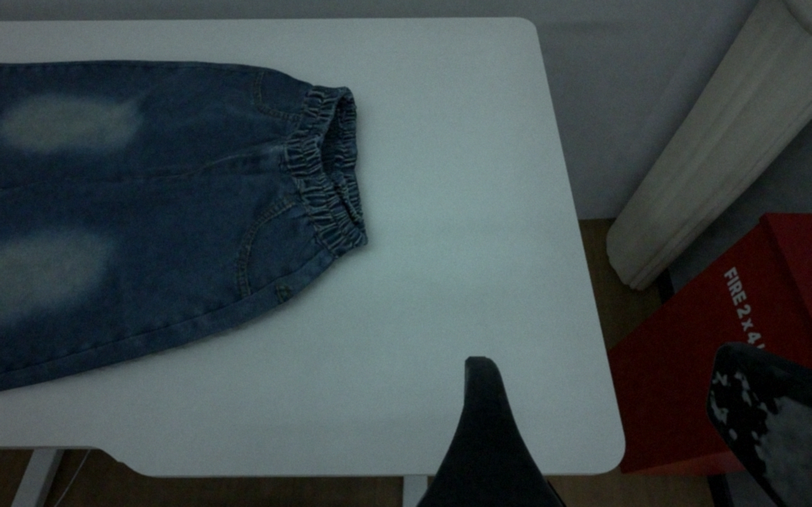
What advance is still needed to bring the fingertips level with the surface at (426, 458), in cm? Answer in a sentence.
For the fingertips to be even with the surface at (426, 458), the arm must advance 21 cm.

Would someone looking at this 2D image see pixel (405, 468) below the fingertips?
Yes.

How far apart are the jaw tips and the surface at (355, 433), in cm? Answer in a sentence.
The surface at (355, 433) lies roughly 31 cm from the fingertips.

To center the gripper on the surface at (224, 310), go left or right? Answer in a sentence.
Relative to the end effector, the surface at (224, 310) falls on the left.

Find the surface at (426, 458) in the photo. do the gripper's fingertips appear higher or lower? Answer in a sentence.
The gripper's fingertips are higher in the photo.

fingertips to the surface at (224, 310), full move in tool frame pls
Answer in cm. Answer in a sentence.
Measured from the fingertips in the gripper's frame, the surface at (224, 310) lies 22 cm left, 12 cm down and 30 cm forward.

